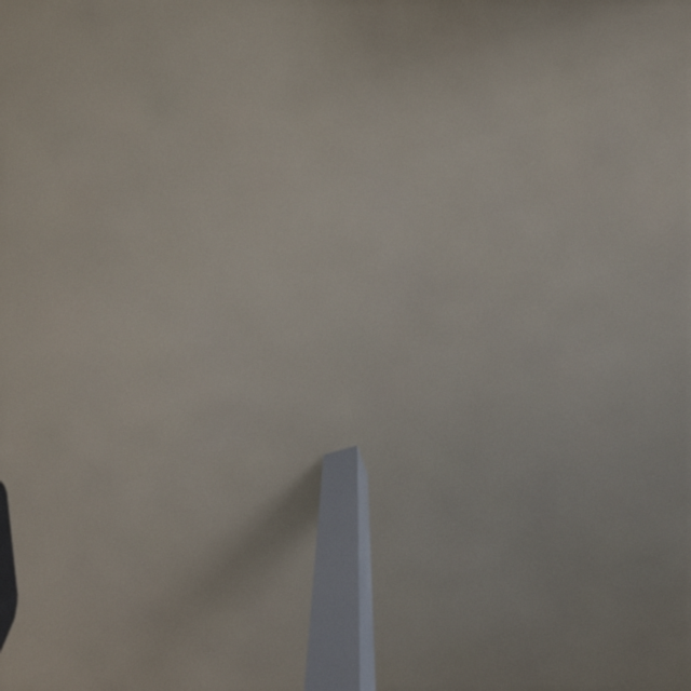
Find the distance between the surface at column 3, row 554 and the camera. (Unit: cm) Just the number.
7.4
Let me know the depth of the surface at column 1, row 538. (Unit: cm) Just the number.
7.3
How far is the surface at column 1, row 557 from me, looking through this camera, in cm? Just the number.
7.3
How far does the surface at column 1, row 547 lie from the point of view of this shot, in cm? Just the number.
7.3
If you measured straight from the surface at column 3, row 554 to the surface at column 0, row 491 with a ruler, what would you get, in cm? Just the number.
0.6
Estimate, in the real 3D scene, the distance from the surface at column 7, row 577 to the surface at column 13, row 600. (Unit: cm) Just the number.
0.3
